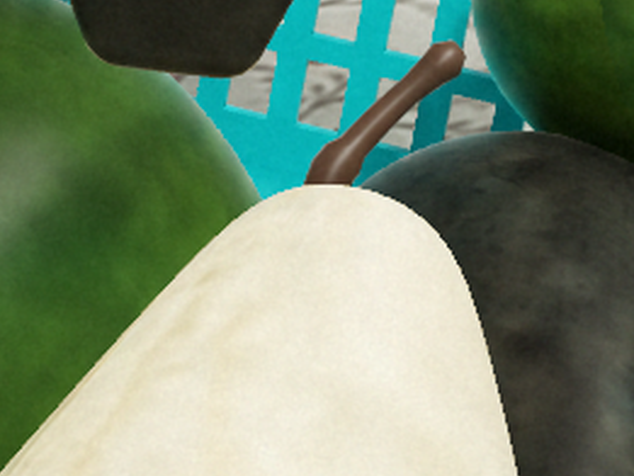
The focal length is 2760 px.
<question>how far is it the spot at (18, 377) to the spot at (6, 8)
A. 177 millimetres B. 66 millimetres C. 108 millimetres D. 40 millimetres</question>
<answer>D</answer>
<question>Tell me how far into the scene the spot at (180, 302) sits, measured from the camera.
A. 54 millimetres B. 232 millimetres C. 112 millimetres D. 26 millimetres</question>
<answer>B</answer>
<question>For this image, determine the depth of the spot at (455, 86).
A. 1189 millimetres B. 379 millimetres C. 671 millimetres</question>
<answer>B</answer>
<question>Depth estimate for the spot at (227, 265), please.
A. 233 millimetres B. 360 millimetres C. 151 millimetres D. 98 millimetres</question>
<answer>A</answer>
